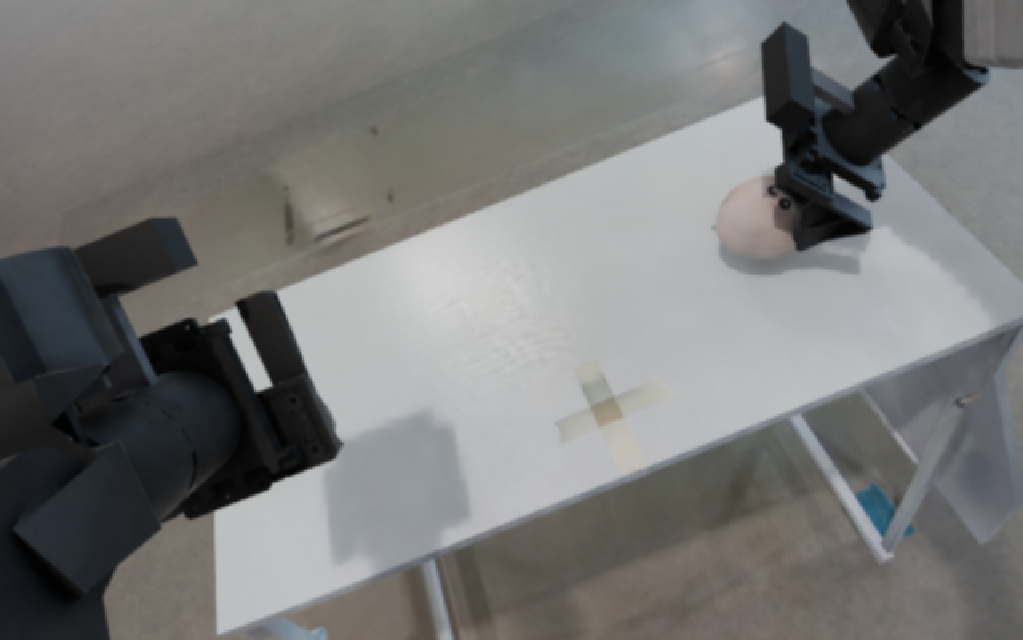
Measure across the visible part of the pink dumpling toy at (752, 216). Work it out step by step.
True span ≈ 7.5 cm
Opposite edges: (751, 179), (754, 257)
Span in the image = sqrt((754 - 751)^2 + (257 - 179)^2) = 78 px
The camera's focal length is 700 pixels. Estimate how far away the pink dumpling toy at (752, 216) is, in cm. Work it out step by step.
Depth = focal length * true span / span in the image = 700 * 7.5 / 78 = 67.3 cm
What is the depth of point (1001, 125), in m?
1.688
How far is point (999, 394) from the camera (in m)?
0.743
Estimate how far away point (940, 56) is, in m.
0.488
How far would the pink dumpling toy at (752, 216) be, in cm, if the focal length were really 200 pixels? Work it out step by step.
Depth = focal length * true span / span in the image = 200 * 7.5 / 78 = 19.2 cm
